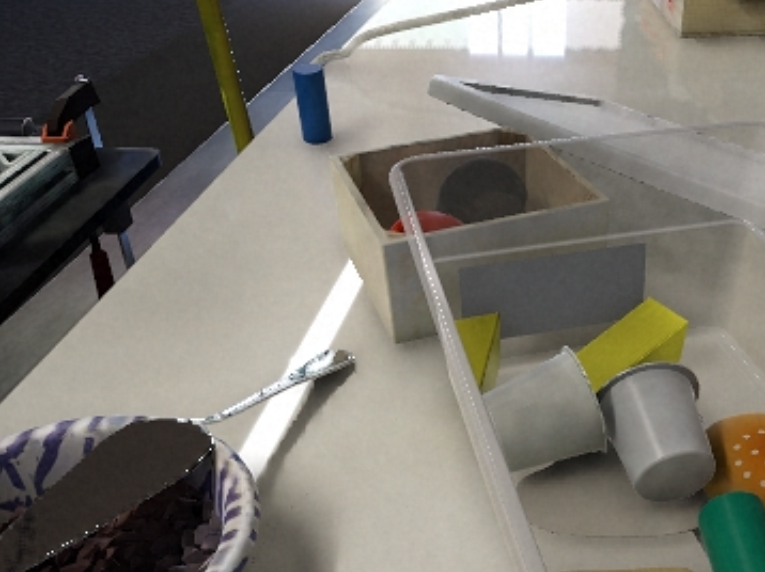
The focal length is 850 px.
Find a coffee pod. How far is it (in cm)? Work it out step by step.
Location: (633, 398)
Endpoints: (640, 365), (679, 499)
Span in pixels = √((679 − 640)² + (499 − 365)²) = 140 px
Physical span ≈ 5.9 cm
Depth = focal length × physical span / span in pixels = 850 × 5.9 / 140 = 35.8 cm
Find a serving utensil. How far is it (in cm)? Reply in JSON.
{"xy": [122, 468], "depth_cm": 33.9}
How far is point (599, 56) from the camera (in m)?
0.916
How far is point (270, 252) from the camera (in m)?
0.574
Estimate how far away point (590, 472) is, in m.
0.382
